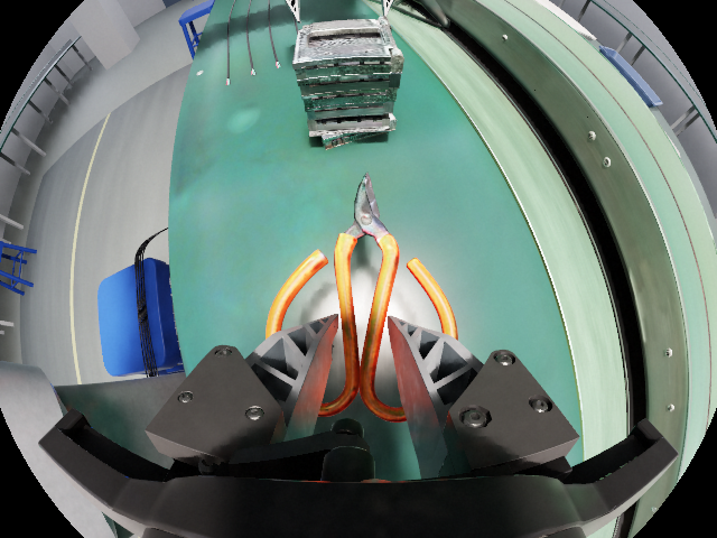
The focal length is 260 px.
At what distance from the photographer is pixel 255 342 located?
7.71 inches

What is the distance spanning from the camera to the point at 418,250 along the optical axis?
0.697 ft

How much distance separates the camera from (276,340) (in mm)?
77

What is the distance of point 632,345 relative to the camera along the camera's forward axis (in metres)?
0.186

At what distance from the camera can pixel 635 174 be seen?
138 millimetres

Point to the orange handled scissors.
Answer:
[356,374]

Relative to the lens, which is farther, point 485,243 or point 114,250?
point 114,250

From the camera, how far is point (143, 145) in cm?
121.3

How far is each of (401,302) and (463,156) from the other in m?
0.160

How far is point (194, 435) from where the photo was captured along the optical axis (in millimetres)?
32

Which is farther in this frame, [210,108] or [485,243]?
[210,108]

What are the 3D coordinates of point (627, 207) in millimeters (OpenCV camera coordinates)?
(268, -61, 160)

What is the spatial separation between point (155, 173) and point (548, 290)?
1744 millimetres

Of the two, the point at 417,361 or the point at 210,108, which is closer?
the point at 417,361

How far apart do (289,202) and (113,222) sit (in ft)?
5.406

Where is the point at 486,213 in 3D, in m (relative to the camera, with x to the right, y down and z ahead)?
(0.118, -0.051, 0.221)

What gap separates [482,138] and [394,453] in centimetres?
31.6

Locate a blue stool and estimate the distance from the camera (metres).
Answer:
[122, 350], 0.483 metres

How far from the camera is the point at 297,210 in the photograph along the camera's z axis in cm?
22.3

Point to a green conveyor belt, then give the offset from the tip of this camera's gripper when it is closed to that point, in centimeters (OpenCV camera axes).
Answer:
(565,61), offset (25.1, -27.7, 6.1)
